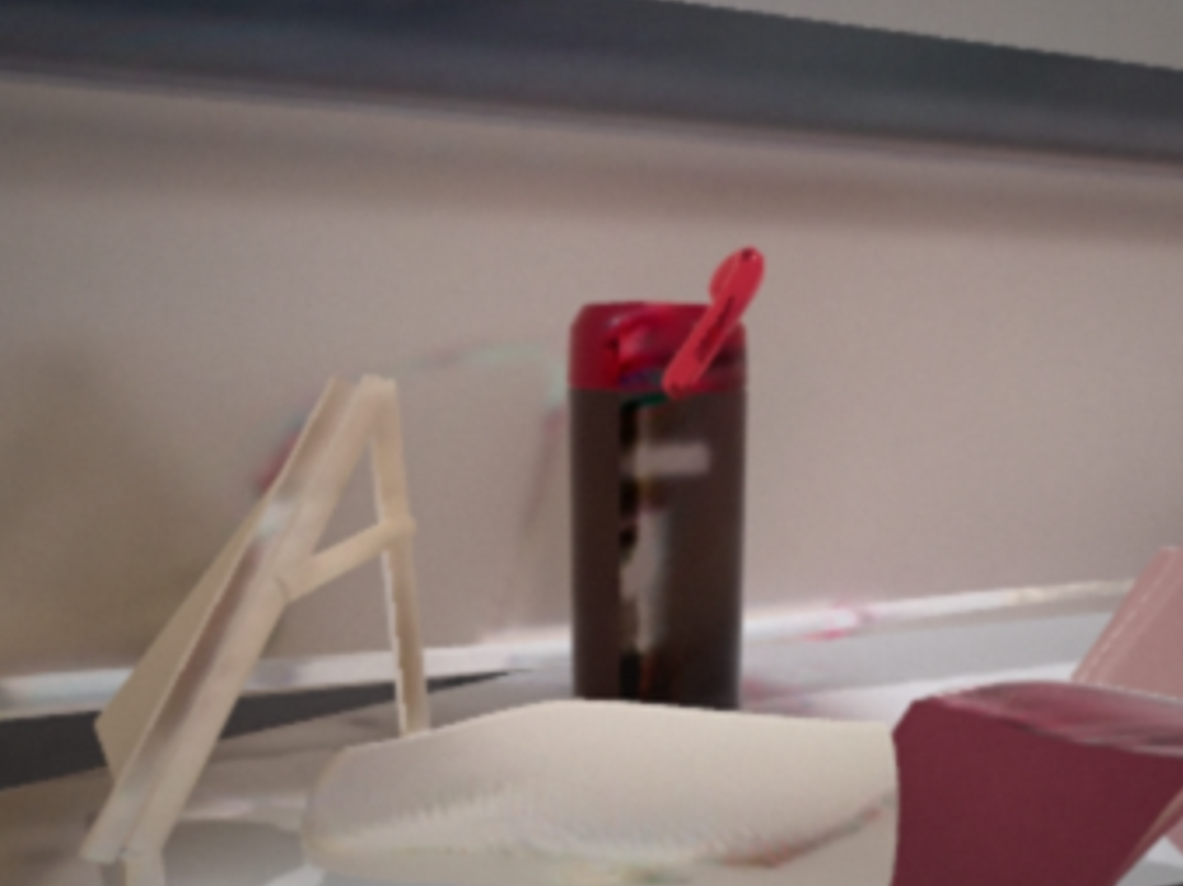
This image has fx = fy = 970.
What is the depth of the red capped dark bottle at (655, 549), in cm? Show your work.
Physical span ≈ 6.3 cm
Opposite edges: (570, 548), (744, 551)
Span in pixels = √((744 − 570)² + (551 − 548)²) = 174 px
Distance from the camera = focal length × physical span / span in pixels = 970 × 6.3 / 174 = 35.1 cm
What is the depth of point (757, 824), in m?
0.244
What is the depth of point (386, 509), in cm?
28.8
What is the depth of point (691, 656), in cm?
34.5
